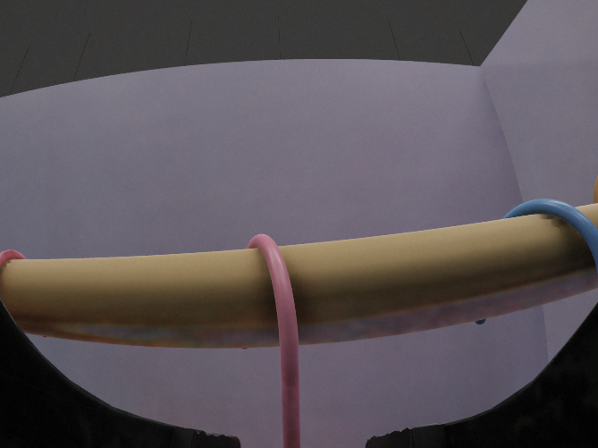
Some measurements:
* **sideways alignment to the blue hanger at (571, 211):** right 3.1 inches
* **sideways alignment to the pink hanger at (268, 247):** left 0.4 inches
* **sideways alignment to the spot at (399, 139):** right 4.7 inches
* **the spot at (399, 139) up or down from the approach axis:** up
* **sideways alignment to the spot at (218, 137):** left 5.0 inches
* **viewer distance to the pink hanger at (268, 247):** 3.6 inches
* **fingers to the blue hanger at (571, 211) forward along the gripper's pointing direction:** 0.4 inches
